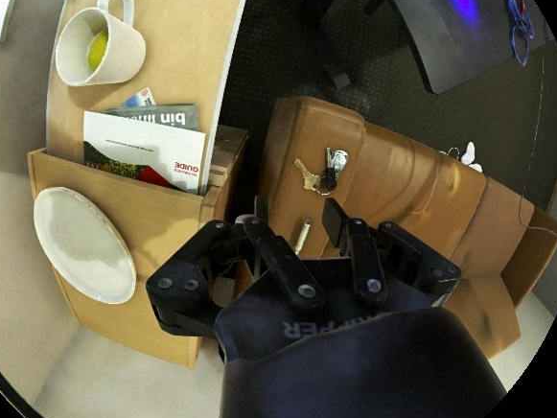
How far above or below the gripper's pointing line does the travel card near 146,100 sit in the in-hand camera?
You need 3.4 inches up.
For the next grasp on the white mug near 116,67, shift left or shift right?
From what I can see, left.
Which way to the travel card near 146,100 from the tool tip, left or right?
The travel card near 146,100? left.
In the gripper's own coordinates, how far up or down is the white mug from its approach axis?
Offset is 5.0 inches up.
Which is closer to the hand's fingertips, the keys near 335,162 or the white plate near 78,249?
Should be the keys.
What translation, sideways and vertical only, points the jaws at the surface at 162,127?
6.2 inches left and 1.8 inches up, roughly.
Range to the white mug?
About 8.1 inches.
To get my fingers lined up with the surface at 124,88, which way and how far do I move sideways?
About 8.8 inches left.
